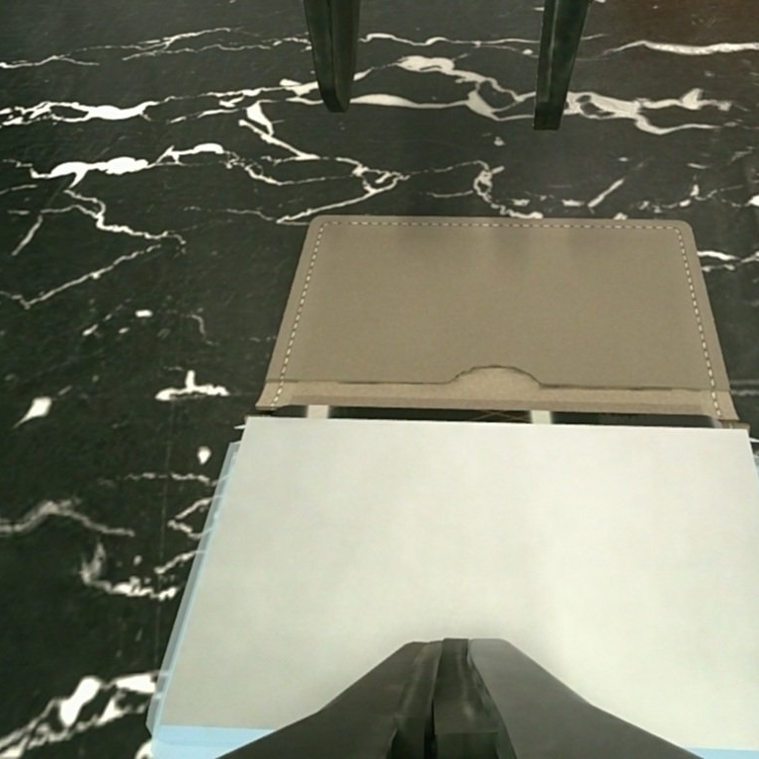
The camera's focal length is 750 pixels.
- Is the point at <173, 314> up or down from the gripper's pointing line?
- Down.
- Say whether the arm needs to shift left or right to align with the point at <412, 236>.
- Left.
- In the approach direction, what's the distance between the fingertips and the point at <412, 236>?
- 134 mm.
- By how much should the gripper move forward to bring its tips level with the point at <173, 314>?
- 111 mm.
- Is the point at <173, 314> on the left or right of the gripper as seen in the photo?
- Left.
